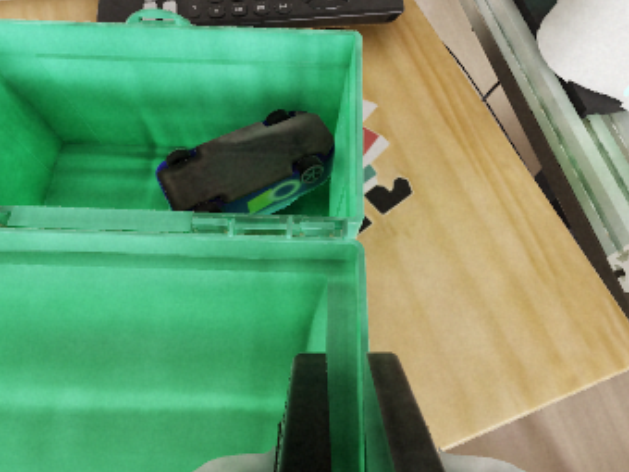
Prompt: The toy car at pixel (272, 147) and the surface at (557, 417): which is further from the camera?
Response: The surface at (557, 417)

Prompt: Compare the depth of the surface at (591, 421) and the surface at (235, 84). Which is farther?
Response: The surface at (591, 421)

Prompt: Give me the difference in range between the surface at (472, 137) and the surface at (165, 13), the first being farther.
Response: 60 millimetres

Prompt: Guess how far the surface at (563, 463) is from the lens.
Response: 980 millimetres

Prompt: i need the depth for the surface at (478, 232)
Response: 184 millimetres

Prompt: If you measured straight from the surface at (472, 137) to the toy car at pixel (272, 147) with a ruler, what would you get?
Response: 104 millimetres

